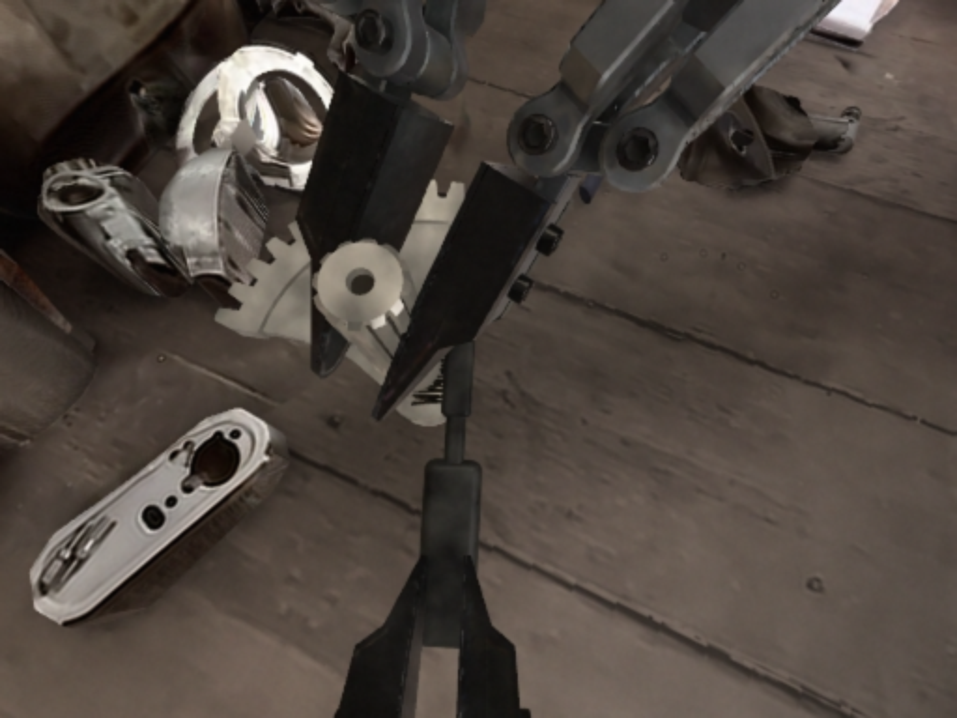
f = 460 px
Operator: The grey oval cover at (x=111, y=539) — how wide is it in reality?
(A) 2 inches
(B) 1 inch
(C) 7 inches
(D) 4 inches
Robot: (A)
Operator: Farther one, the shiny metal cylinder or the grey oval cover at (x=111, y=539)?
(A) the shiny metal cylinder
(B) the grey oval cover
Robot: (A)
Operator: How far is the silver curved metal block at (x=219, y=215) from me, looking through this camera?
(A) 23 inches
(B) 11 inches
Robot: (B)
